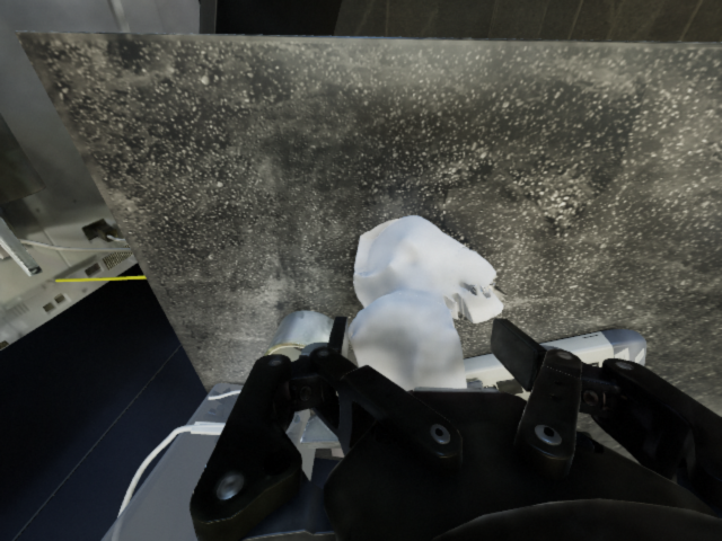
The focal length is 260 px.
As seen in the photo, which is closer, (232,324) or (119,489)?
(232,324)

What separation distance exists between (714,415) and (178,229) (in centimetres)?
34.6

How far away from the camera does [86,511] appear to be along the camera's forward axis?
44.5cm

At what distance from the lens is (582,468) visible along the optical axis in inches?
2.52

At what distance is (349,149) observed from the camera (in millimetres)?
200

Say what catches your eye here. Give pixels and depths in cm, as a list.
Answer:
- white crumpled paper (398,272): 19.2 cm

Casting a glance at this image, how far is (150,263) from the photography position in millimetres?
283

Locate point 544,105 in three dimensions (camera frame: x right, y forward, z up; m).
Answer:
(0.123, 0.173, 0.110)

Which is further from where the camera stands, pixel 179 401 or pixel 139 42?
pixel 179 401

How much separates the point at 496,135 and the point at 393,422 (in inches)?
7.87

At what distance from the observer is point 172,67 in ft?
0.597

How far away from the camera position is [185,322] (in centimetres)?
33.2

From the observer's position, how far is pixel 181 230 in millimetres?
256

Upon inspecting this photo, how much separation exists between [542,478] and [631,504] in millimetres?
35

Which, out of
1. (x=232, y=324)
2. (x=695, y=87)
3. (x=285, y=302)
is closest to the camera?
(x=695, y=87)

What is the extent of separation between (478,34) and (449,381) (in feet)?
3.460

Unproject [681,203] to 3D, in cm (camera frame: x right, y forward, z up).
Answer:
(24.5, 19.8, 5.1)

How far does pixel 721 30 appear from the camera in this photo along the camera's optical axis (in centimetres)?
73.3
